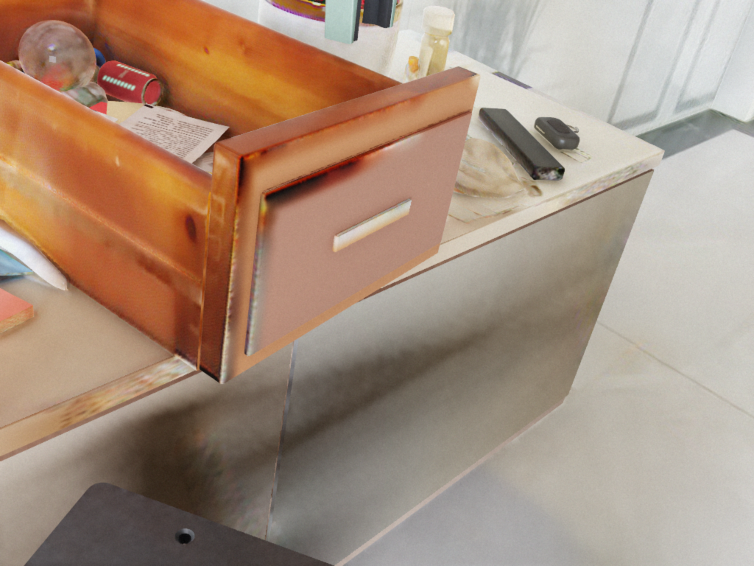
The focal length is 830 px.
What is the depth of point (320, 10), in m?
0.755
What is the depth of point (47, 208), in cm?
53.6
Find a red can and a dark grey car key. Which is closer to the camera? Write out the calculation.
Red can: at (141, 84), depth ≈ 73.6 cm
Dark grey car key: at (557, 133), depth ≈ 89.8 cm
Compare the depths: 73.6 < 89.8
Closer to the camera: red can
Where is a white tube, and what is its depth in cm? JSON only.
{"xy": [34, 256], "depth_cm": 55.0}
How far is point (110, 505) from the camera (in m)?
0.431
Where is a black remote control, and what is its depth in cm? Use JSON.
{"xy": [519, 147], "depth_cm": 84.8}
